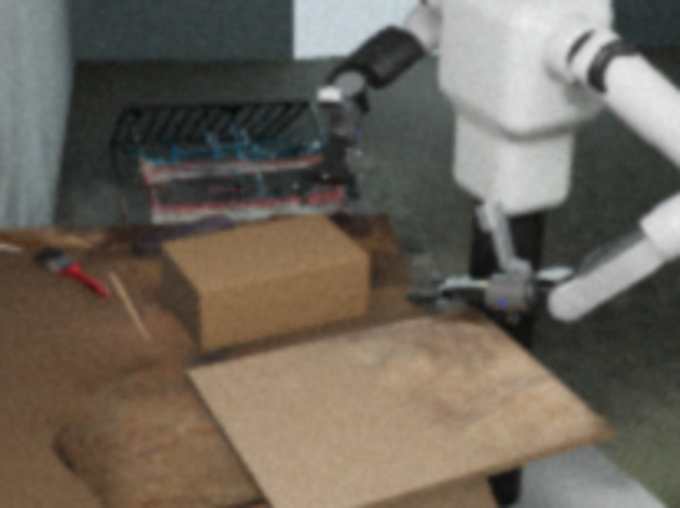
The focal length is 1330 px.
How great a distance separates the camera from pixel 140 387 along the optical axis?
2116 millimetres

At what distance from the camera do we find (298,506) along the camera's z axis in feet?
6.003

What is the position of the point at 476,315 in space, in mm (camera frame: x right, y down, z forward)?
(236, 105, 2296)

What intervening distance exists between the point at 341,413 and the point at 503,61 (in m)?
0.602

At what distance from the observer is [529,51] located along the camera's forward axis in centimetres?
204.4

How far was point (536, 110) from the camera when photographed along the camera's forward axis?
2093mm

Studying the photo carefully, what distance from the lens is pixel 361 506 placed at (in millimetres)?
1832

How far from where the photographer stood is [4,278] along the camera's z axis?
2.431 m

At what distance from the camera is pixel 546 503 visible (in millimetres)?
2569

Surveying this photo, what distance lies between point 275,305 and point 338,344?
0.126m

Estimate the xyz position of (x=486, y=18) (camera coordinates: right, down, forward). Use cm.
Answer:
(23.2, -37.2, 208.9)

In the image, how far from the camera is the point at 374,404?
6.730 feet
